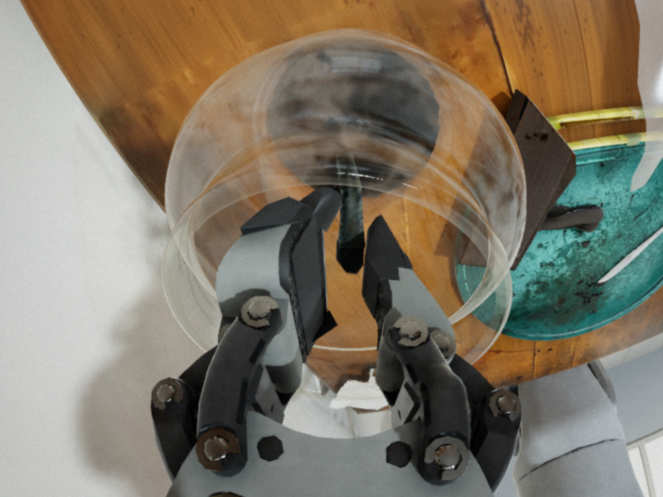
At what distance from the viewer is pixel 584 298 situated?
308 mm

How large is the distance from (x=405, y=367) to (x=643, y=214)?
12.95 inches

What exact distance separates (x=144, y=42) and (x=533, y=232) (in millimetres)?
326

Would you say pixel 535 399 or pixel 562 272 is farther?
pixel 535 399

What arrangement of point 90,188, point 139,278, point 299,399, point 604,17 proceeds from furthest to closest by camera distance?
point 299,399
point 139,278
point 90,188
point 604,17

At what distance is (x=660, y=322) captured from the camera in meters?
0.346

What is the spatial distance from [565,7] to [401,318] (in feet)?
0.756

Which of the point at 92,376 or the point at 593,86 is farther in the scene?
the point at 92,376

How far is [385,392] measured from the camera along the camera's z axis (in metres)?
0.100

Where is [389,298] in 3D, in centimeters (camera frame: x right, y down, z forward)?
(1.7, 1.4, 9.9)

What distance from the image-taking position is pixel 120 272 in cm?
26.6

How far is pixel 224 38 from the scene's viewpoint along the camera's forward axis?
19.1cm

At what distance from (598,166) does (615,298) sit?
197mm

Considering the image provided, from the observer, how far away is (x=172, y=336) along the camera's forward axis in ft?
0.988

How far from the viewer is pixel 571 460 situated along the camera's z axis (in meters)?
0.374

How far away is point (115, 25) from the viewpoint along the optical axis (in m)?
0.179

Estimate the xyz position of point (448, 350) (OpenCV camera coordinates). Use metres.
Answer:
(0.031, 0.027, 0.084)

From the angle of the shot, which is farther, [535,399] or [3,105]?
[535,399]

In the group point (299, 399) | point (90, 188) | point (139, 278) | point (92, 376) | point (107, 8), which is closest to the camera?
point (107, 8)

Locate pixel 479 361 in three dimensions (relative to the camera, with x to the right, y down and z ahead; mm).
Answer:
(198, 152, 415)

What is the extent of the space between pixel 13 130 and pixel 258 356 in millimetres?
286

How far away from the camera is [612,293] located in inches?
11.89

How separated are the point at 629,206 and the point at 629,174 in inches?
1.45
